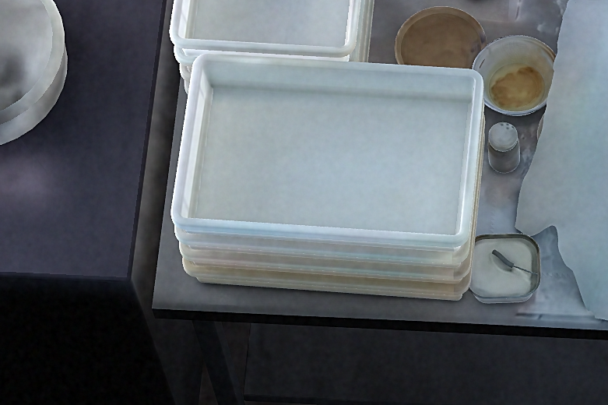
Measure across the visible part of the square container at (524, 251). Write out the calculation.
Real span ≈ 11.1 cm
Endpoints: (504, 233), (504, 302)
Span in the image = 302 - 233 = 69 px
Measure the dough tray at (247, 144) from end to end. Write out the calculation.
Real span ≈ 46.2 cm
Endpoints: (181, 140), (476, 161)
Span in the image = √((476 - 181)² + (161 - 140)²) = 296 px
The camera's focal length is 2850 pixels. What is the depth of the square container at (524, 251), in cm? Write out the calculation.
Depth = focal length · real span / span in the image = 2850 · 11.1 / 69 = 458.5 cm
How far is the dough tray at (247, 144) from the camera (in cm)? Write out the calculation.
Depth = focal length · real span / span in the image = 2850 · 46.2 / 296 = 444.8 cm
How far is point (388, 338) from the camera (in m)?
5.140
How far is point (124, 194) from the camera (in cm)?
462.2
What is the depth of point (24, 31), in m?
4.654
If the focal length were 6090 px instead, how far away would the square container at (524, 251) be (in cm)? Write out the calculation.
Depth = focal length · real span / span in the image = 6090 · 11.1 / 69 = 979.7 cm
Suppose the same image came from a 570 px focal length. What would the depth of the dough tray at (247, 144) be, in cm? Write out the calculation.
Depth = focal length · real span / span in the image = 570 · 46.2 / 296 = 89.0 cm
